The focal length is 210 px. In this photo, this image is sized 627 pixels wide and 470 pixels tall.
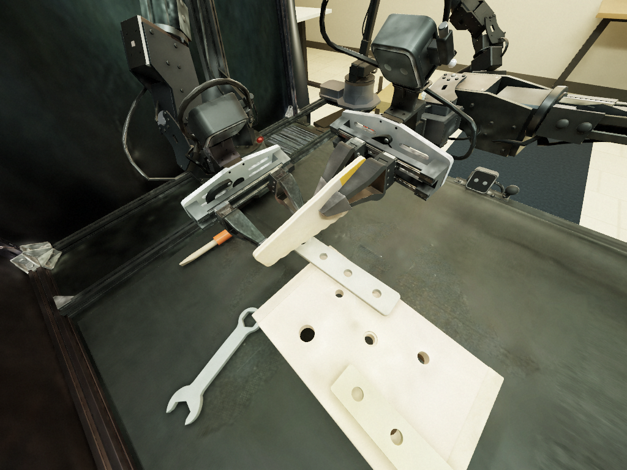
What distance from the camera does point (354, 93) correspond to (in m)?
0.72

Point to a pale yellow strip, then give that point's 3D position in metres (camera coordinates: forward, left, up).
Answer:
(411, 450), at (0.155, -0.072, -0.158)

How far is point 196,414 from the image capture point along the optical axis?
0.27 m

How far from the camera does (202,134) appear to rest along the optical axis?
0.19m

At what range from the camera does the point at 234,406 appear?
0.925 feet

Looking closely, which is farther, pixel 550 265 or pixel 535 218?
pixel 535 218

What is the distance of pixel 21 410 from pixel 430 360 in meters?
0.43

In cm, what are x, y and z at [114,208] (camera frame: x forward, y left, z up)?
(49.1, 46.3, 6.2)

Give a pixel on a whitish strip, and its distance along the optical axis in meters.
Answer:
(334, 265), 0.250 meters

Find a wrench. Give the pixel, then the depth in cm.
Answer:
(220, 358), 30.8 cm

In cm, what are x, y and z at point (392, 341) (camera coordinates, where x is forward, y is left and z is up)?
(20.5, -7.6, -10.3)

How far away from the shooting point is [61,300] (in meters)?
0.36

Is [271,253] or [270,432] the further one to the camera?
[270,432]

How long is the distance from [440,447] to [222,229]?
461 millimetres

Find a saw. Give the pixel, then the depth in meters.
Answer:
(307,224), 0.240 meters

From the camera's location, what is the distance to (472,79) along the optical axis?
24.8cm

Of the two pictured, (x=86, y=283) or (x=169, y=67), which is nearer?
(x=169, y=67)

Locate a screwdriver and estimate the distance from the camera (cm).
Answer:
[209, 246], 42.3 cm

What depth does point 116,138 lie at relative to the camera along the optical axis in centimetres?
43.3

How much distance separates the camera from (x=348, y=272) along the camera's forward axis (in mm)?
251

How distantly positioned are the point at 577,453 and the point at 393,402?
10.53 inches

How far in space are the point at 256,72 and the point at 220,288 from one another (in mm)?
581
